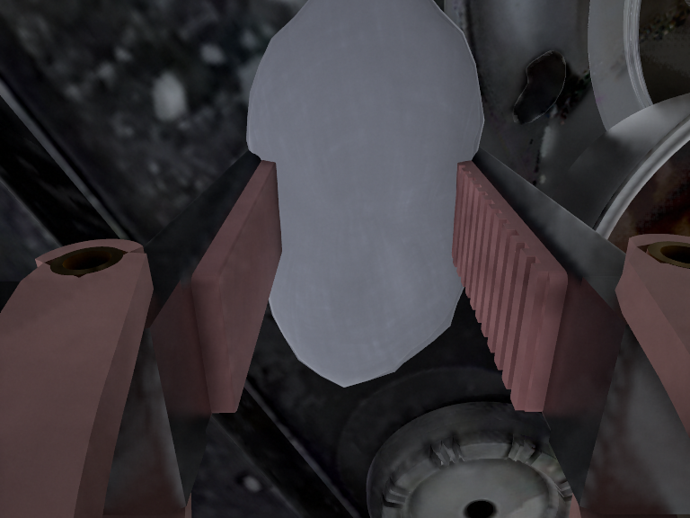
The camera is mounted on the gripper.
| point (33, 428) z distance from camera | 3 cm. |
| point (634, 223) camera depth | 20 cm. |
| point (276, 442) distance from viewpoint | 17 cm. |
| point (569, 220) z distance from camera | 7 cm. |
| point (562, 27) camera depth | 26 cm. |
| point (226, 388) z-depth | 6 cm. |
